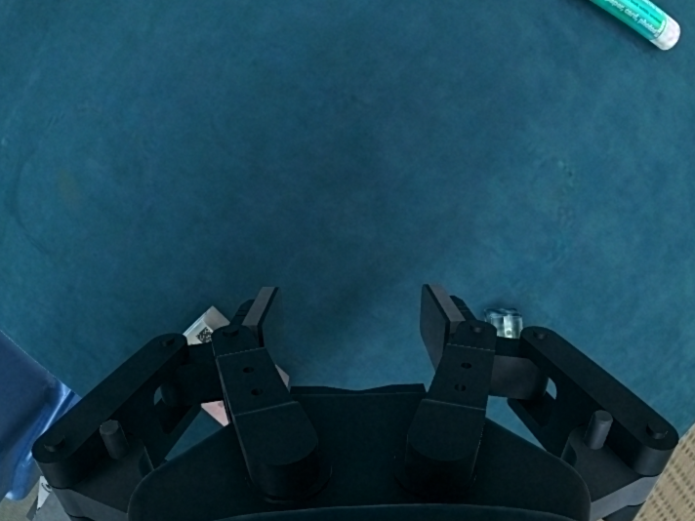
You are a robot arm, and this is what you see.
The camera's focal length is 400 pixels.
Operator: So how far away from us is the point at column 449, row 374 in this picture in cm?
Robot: About 8.1 centimetres
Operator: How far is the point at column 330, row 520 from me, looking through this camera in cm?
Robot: About 2.6 centimetres
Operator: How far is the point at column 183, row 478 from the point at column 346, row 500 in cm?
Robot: About 2.9 centimetres
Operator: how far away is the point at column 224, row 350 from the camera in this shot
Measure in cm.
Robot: About 10.1 centimetres
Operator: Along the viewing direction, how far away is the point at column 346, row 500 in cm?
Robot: About 5.6 centimetres
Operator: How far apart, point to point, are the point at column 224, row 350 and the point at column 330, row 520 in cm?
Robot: About 8.2 centimetres
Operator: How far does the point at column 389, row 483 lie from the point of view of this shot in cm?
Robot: About 5.9 centimetres
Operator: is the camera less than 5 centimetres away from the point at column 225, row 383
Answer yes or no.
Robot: No
